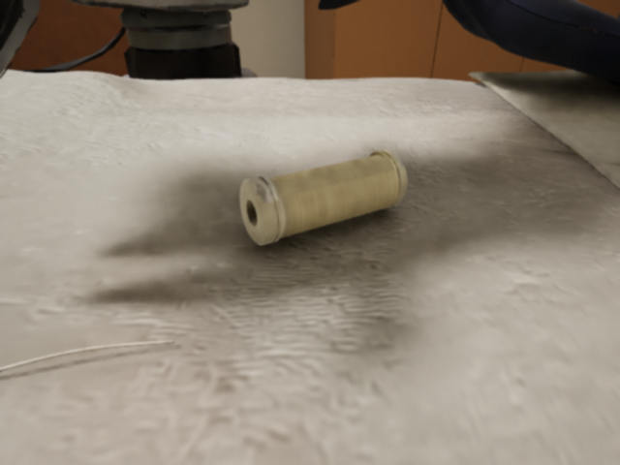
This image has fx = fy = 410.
- How far is the pale yellow thread spool located at (x=335, y=189) from pixel (x=444, y=171), in mm?
- 67 millimetres.
- how far is it pixel (x=115, y=422) to pixel (x=455, y=225)
Give it in mm.
- 106 millimetres.
- Say the depth of pixel (x=115, y=422). Give it in mm.
- 66 millimetres.
- the depth at the pale yellow thread spool located at (x=335, y=189), in mm?
- 117 millimetres.
- how far apart pixel (x=53, y=262) and pixel (x=594, y=73)
Give it in mm.
- 274 millimetres.
- What depth would a depth sensor at the camera report for pixel (x=397, y=291), in mm?
- 102 millimetres.
